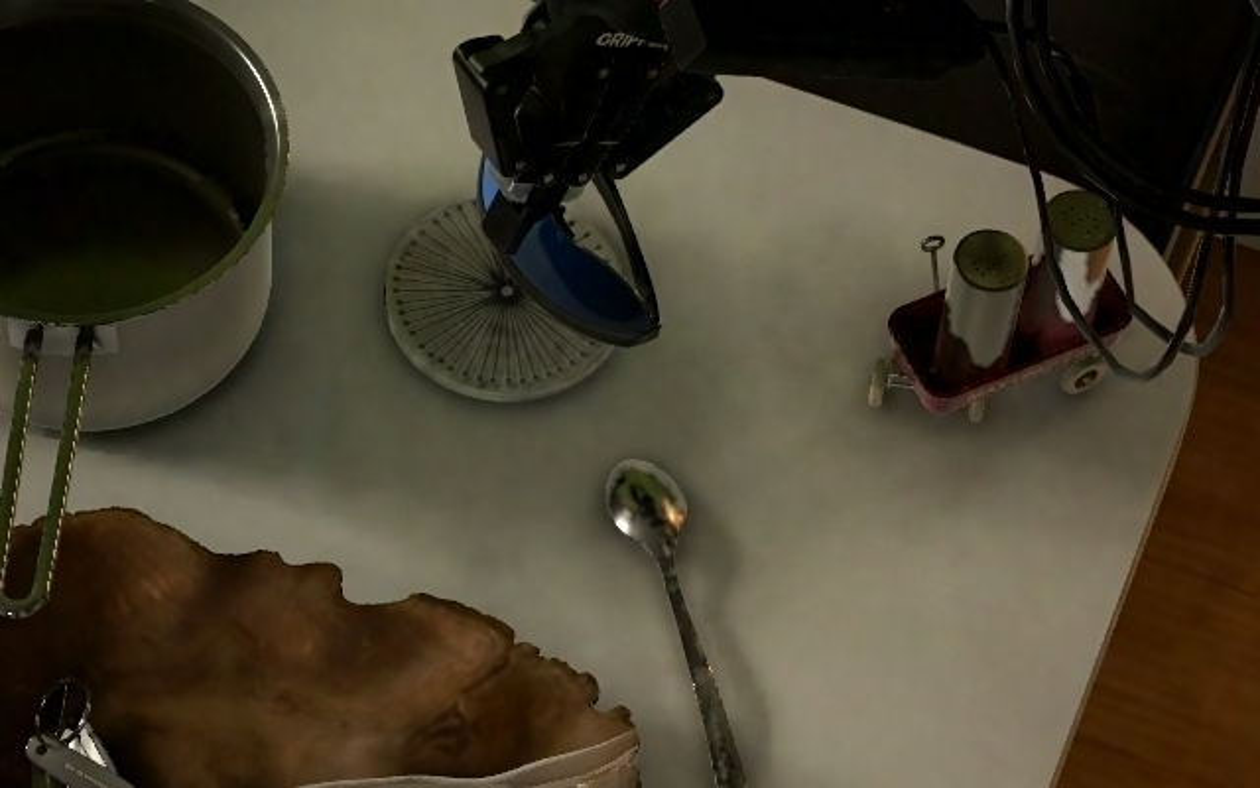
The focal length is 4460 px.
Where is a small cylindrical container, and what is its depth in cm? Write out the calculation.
Pixel: (971, 320)
Opposite edges: (943, 304), (1017, 319)
Size in pixels = sqrt((1017 - 943)^2 + (319 - 304)^2) = 76 px
Actual size: about 3.1 cm
Depth = focal length * actual size / size in pixels = 4460 * 3.1 / 76 = 181.9 cm
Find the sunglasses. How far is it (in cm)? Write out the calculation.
Pixel: (589, 284)
Opposite edges: (547, 206), (637, 345)
Size in pixels = sqrt((637 - 547)^2 + (345 - 206)^2) = 166 px
Actual size: about 6.8 cm
Depth = focal length * actual size / size in pixels = 4460 * 6.8 / 166 = 182.7 cm
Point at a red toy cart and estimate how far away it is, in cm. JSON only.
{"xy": [914, 324], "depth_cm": 189.7}
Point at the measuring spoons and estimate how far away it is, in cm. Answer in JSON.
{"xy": [69, 767], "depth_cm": 176.5}
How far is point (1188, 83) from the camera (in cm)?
227.0
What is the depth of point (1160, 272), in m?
1.95
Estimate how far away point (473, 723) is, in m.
1.77
